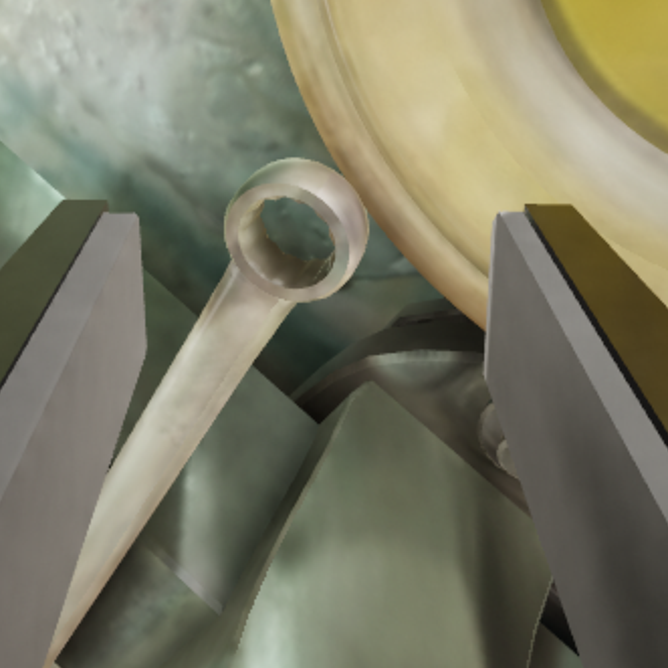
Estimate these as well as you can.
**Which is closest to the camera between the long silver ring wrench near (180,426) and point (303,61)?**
the long silver ring wrench near (180,426)

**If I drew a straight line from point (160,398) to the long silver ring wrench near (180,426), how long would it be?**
6 millimeters

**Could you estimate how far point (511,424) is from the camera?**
72 millimeters

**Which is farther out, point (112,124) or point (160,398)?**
point (112,124)

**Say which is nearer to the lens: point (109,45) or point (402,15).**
point (402,15)

